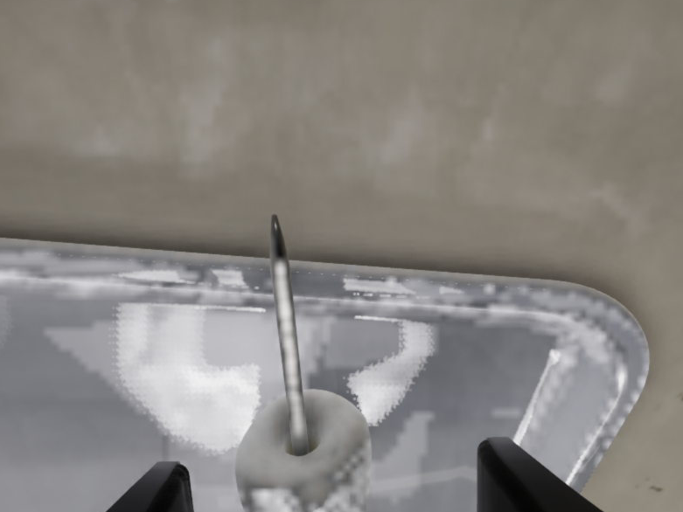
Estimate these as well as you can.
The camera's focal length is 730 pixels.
Depth to the metal skewer at x=297, y=438, please.
A) 10.8 cm
B) 6.4 cm
A)
Pixel x=254, y=290 — depth?
A) 27.9 cm
B) 60.1 cm
C) 13.0 cm
C)
Of pixel x=559, y=509 and pixel x=421, y=83, which has the smaller depth?
A) pixel x=559, y=509
B) pixel x=421, y=83
A)
